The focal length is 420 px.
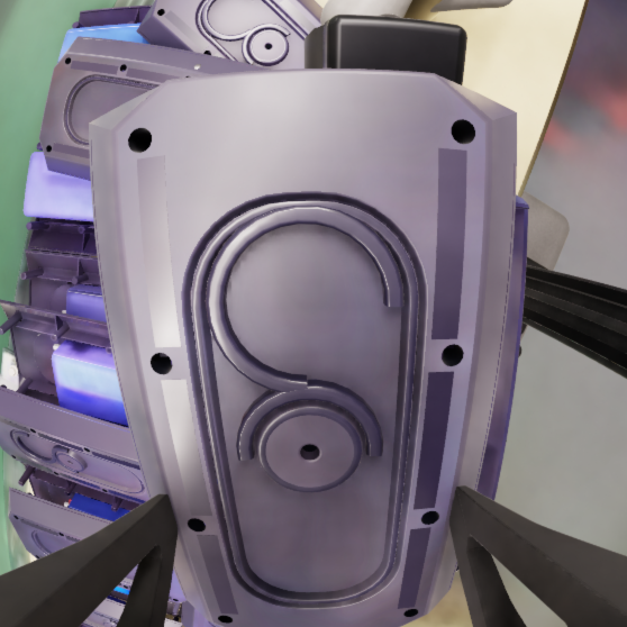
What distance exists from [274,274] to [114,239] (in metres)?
0.037

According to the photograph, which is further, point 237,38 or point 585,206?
point 585,206

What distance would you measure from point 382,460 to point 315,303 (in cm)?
4.5

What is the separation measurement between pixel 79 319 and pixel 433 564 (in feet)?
0.900

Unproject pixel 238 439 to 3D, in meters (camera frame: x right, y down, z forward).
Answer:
(-0.018, 0.030, 0.098)

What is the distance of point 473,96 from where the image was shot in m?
0.081

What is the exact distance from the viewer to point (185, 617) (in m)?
0.339

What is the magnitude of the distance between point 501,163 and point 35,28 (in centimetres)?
43.8

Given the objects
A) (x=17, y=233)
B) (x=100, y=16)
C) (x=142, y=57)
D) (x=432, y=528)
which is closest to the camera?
(x=432, y=528)

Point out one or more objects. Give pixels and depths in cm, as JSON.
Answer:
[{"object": "dark elongated casing", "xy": [337, 300], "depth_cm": 9.3}]

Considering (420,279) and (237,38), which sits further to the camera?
(237,38)

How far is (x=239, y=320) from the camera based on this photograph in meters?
0.094

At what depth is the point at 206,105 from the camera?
0.253ft

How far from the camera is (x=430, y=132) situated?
7.9cm

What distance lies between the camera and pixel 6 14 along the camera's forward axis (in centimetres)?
27.5

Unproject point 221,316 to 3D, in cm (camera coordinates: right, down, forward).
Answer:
(-2.0, 0.0, 9.0)

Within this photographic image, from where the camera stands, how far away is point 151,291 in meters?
0.087

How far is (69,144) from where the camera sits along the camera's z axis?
10.04 inches
